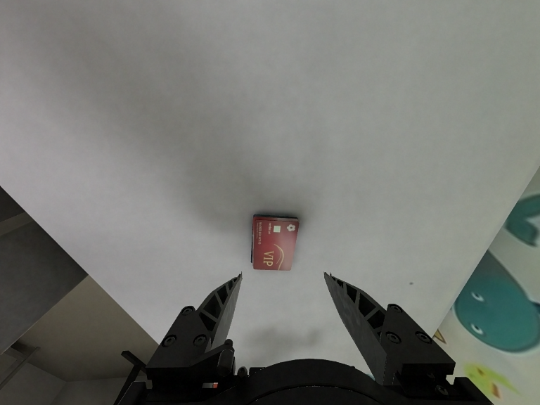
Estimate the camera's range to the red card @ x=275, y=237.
I'd estimate 21.1 cm.

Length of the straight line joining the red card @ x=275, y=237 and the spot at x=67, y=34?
It's about 25.2 cm.

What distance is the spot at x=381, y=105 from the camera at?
Its depth is about 15.5 cm.

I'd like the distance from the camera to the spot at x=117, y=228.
It's roughly 21.7 cm from the lens.

